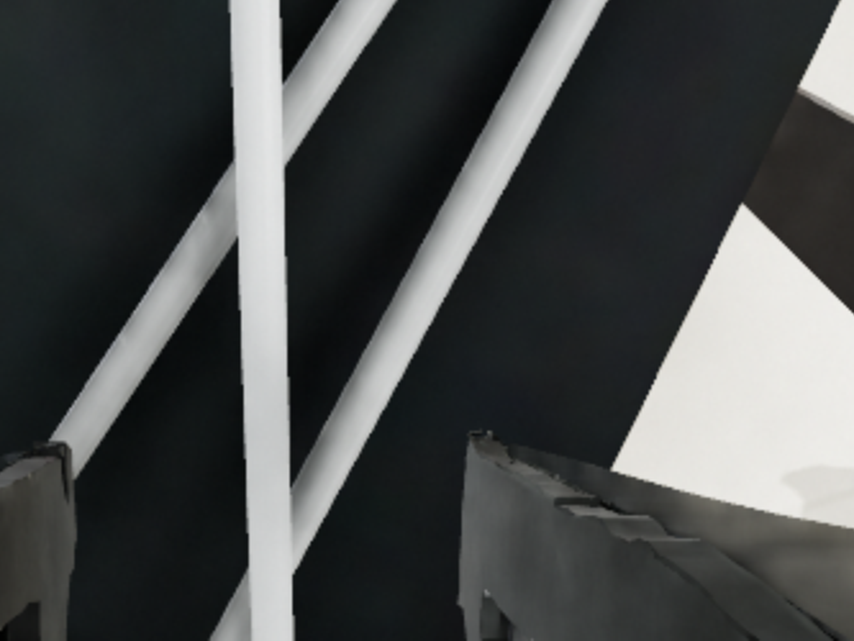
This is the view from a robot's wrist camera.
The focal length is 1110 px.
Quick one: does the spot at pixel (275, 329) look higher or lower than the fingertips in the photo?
higher
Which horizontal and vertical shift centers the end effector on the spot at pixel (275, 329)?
0 cm to the right and 1 cm up
